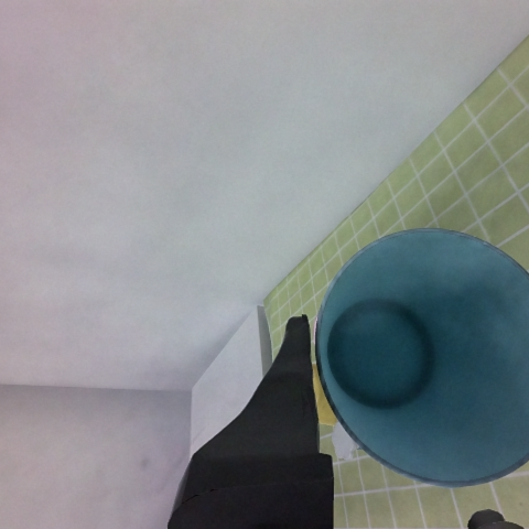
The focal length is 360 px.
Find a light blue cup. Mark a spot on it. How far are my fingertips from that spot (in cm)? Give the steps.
Where the fingertips would meet: pixel (425, 331), depth ~ 12.2 cm
Light blue cup: pixel (471, 397), depth ~ 14.3 cm
Ahead = object depth - fingertip depth = 14.3 - 12.2 = 2.1 cm
Right of the fingertips ~ 2.6 cm
Down from the fingertips ~ 3.0 cm
Total distance = sqrt(ahead**2 + right**2 + down**2) = sqrt(2.1**2 + 2.6**2 + 3.0**2) = 4.5 cm
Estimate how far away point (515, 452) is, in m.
0.105
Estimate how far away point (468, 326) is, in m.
0.152
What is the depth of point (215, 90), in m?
0.416
